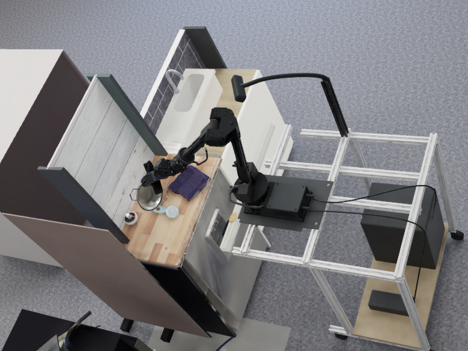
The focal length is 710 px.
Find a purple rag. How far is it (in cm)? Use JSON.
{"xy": [193, 187], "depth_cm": 227.1}
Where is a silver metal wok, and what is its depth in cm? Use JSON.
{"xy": [146, 202], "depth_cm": 221.6}
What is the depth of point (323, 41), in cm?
324.7
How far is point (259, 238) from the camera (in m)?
2.671
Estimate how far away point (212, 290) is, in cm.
240.1
